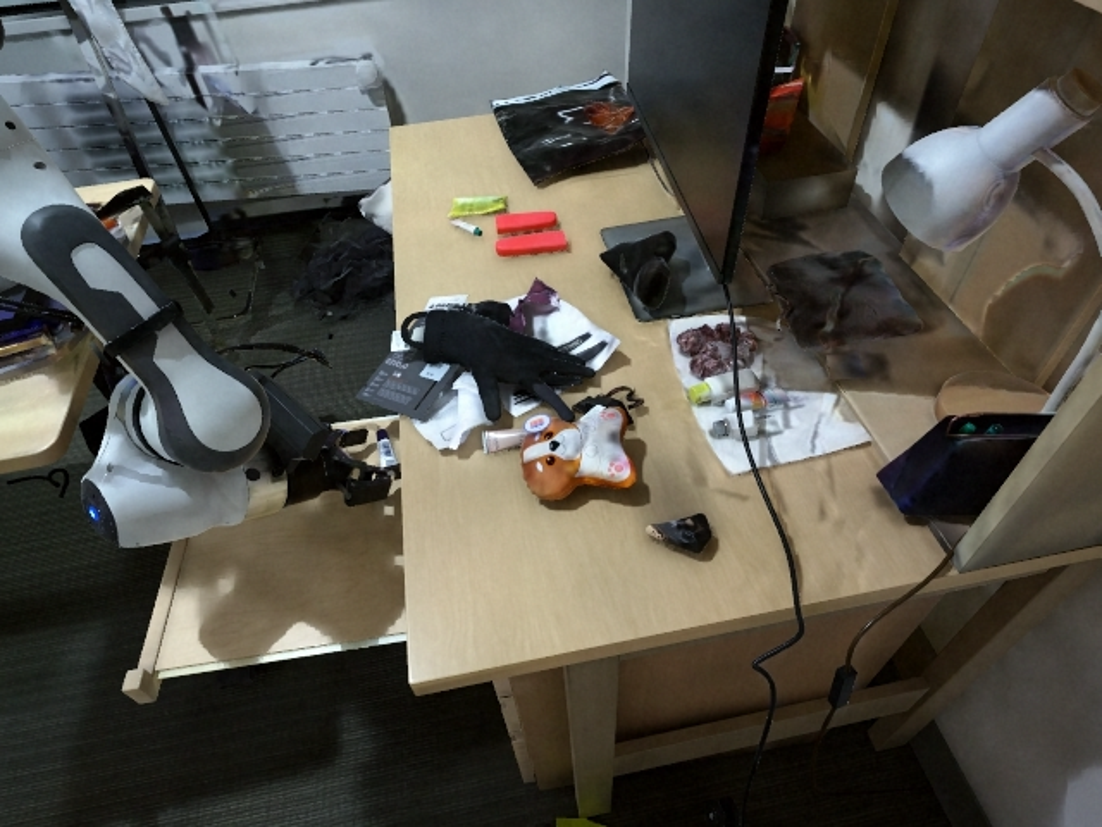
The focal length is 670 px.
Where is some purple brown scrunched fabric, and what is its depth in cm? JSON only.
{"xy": [705, 355], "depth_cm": 89.2}
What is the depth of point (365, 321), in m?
2.213
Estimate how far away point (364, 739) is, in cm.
132.9
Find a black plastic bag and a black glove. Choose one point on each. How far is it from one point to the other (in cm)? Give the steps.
Black plastic bag: pixel (539, 130), depth ≈ 136.5 cm
Black glove: pixel (465, 329), depth ≈ 89.0 cm
Difference across the image ≈ 47.6 cm
Depth difference = 136.5 − 89.0 = 47.5 cm
Distance = √(difference across the image² + depth difference²) = √(47.6² + 47.5²) = 67.2 cm
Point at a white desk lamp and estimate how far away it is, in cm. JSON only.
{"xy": [947, 214], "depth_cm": 65.4}
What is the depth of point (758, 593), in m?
0.681
